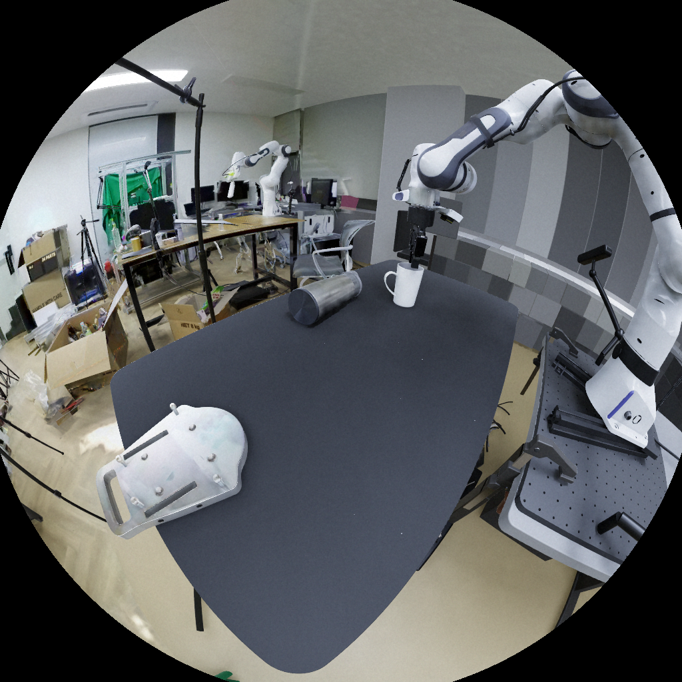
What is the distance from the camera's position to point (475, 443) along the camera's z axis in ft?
1.18

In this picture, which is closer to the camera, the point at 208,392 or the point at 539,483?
the point at 539,483

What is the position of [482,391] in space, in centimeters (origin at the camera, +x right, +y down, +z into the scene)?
(30.7, 10.9, 46.9)

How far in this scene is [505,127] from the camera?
0.27m

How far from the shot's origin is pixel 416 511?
27.0 centimetres

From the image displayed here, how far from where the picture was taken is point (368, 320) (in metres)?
0.68

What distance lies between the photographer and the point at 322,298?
598mm

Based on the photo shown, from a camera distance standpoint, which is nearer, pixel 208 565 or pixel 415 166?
pixel 208 565

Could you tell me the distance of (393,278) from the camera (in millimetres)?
976

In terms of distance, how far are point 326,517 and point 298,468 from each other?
0.09 meters

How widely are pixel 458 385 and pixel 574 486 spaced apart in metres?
0.32

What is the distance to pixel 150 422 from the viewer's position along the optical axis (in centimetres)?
33.9

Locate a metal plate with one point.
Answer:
[216,443]

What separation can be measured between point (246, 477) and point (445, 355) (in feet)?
1.65

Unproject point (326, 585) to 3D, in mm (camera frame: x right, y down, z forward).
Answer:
(-17, 282, 186)

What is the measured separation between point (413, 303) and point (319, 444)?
564 mm

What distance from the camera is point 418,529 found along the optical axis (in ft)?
0.81

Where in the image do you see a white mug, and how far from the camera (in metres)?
(405, 273), 0.697 metres

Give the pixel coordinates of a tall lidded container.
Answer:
[306,313]

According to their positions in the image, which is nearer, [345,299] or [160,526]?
[160,526]
